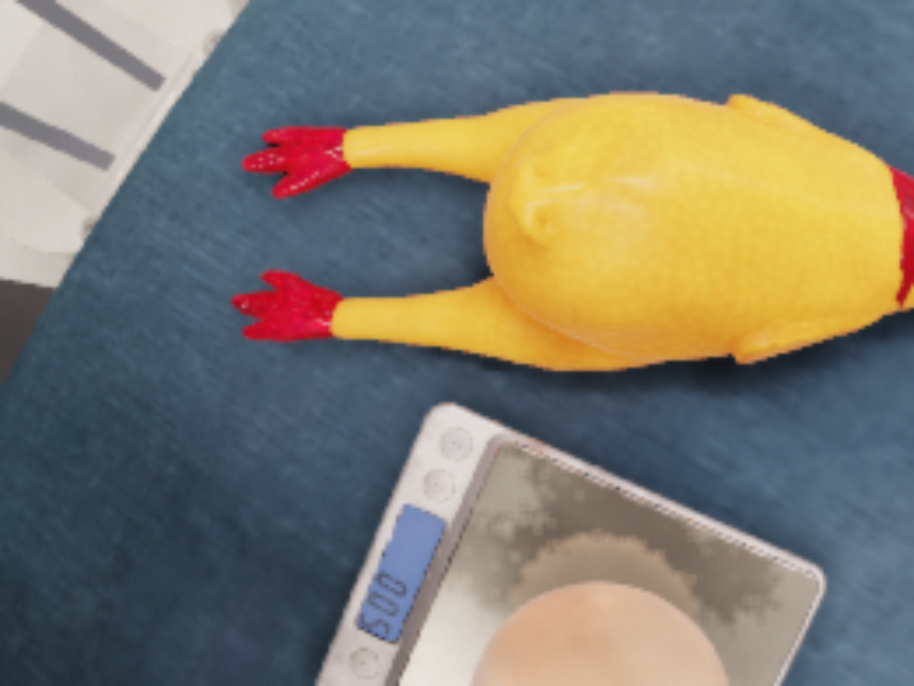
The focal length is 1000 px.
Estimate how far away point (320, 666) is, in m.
0.294
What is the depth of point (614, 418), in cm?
29.0
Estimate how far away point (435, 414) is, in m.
0.281
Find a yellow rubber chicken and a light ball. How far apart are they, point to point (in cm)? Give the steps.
Yellow rubber chicken: pixel (698, 222), depth ≈ 22.7 cm
Light ball: pixel (579, 666), depth ≈ 20.8 cm
Gap across the image ≈ 10.2 cm
Depth gap = 22.7 - 20.8 = 1.9 cm
Distance = √(gap across the image² + depth gap²) = √(10.2² + 1.9²) = 10.4 cm
